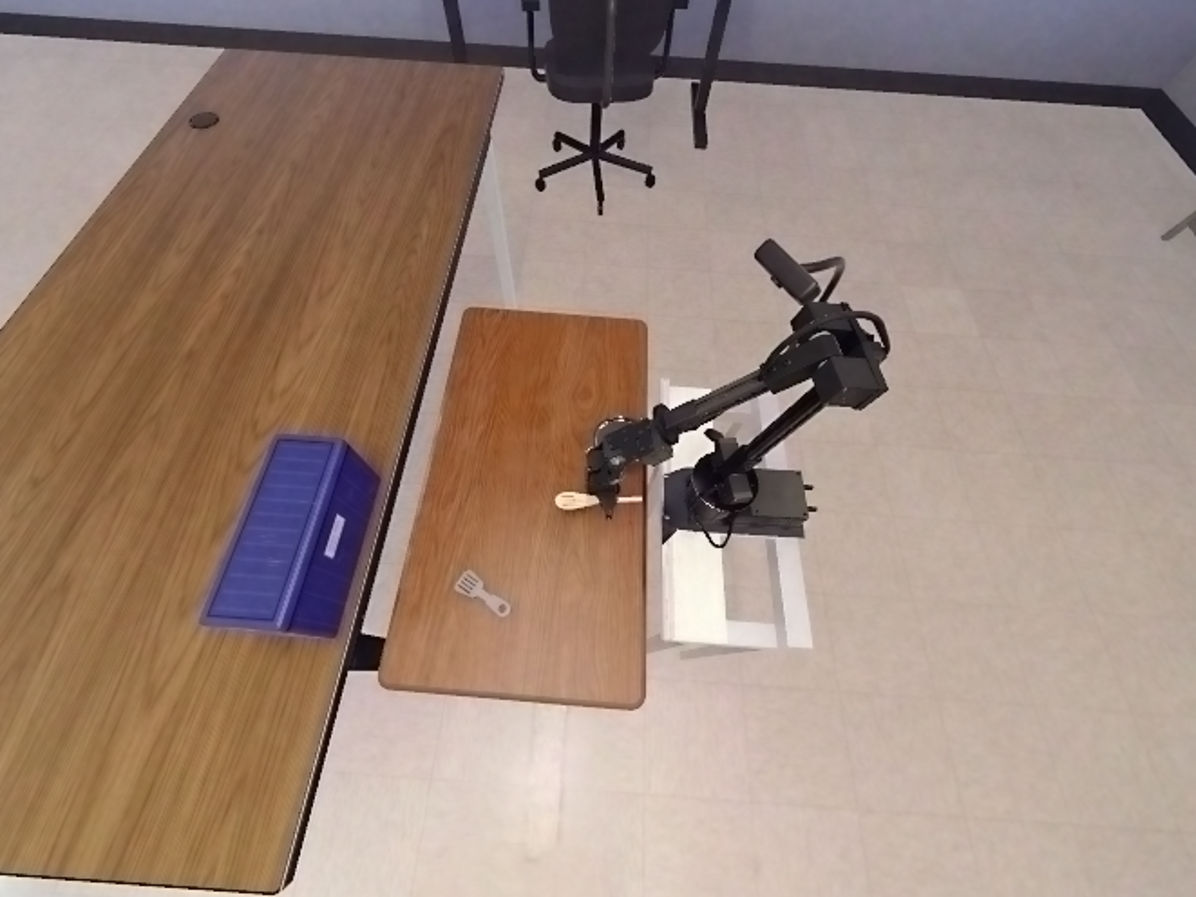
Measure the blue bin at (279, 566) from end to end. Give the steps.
True size ≈ 23.6 cm
Edges: (266, 634), (322, 435)
Size in the image = √((322 - 266)² + (634 - 435)²) = 207 px
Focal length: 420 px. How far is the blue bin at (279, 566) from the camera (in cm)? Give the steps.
Depth = focal length · true size / size in the image = 420 · 23.6 / 207 = 47.9 cm
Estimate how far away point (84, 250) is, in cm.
80.7
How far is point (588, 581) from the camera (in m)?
0.68
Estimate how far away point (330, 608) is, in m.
0.52
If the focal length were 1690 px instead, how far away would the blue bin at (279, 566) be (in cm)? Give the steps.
Depth = focal length · true size / size in the image = 1690 · 23.6 / 207 = 192.7 cm
